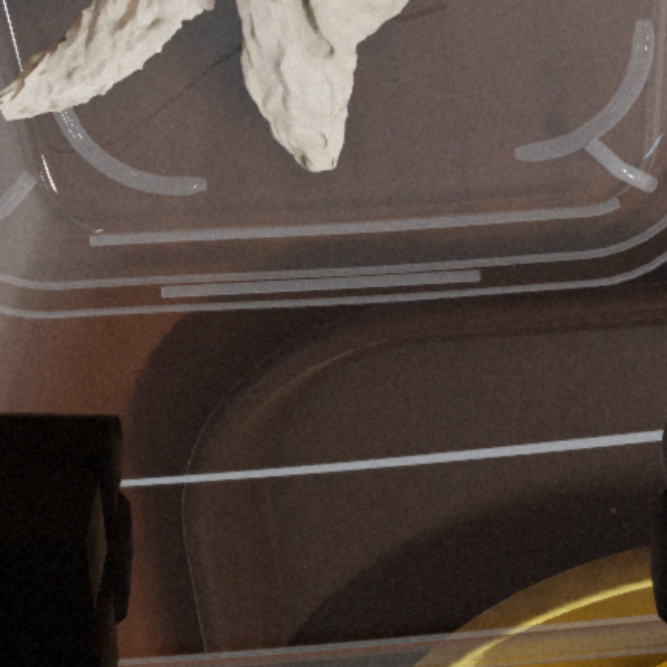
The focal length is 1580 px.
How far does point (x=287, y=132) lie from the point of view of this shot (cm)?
About 24.7 cm.
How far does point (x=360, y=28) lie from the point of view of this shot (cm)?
About 23.5 cm.
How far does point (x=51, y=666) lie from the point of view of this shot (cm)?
About 11.4 cm.
